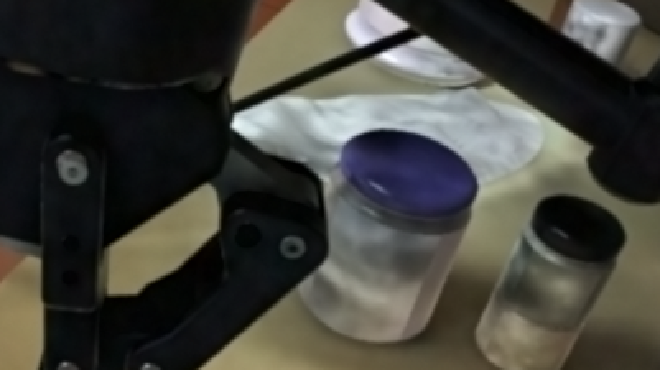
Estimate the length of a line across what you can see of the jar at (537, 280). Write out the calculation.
True span ≈ 5.1 cm
Edges: (505, 264), (592, 308)
Apparent span = √((592 − 505)² + (308 − 264)²) = 97 px
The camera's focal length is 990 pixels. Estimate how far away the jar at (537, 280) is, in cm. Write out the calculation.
Depth = focal length × true span / apparent span = 990 × 5.1 / 97 = 52.1 cm
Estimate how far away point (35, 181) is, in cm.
19.9
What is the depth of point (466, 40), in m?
0.313
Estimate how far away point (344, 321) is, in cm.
54.9
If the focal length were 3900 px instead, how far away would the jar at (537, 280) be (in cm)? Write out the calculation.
Depth = focal length × true span / apparent span = 3900 × 5.1 / 97 = 205.1 cm
